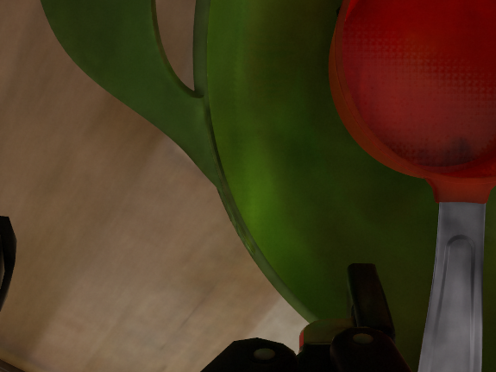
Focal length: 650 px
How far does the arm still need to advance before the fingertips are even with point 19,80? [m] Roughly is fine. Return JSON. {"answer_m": 0.09}
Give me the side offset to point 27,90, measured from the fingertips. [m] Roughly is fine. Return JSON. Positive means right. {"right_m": -0.14}
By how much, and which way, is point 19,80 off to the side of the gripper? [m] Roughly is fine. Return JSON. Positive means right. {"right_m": -0.15}
